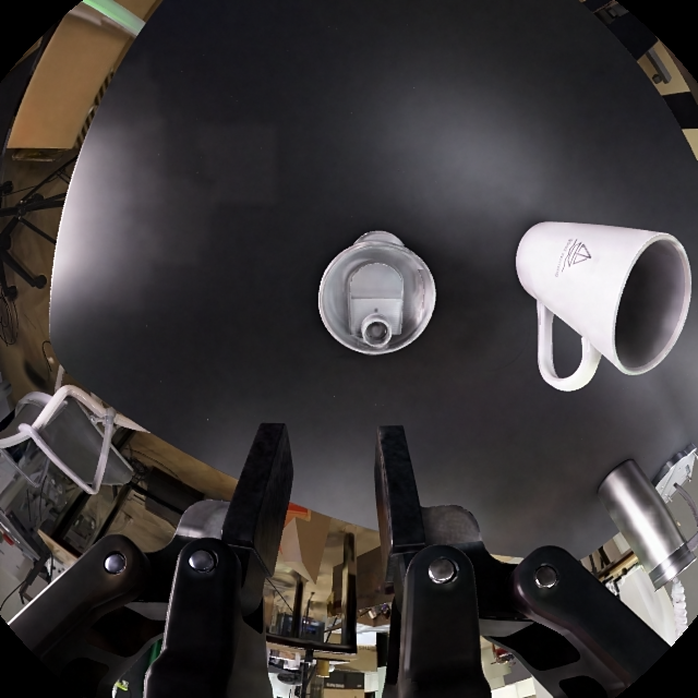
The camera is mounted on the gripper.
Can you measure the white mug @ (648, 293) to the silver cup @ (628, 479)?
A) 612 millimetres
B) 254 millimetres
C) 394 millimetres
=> C
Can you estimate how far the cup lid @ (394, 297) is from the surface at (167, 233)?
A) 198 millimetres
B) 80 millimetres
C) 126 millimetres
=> A
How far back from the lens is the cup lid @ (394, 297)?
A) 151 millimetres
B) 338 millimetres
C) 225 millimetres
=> C
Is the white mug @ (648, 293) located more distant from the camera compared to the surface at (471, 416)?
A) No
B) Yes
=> A
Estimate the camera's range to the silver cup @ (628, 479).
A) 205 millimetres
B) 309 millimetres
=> B
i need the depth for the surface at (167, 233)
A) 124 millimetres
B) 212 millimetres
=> B
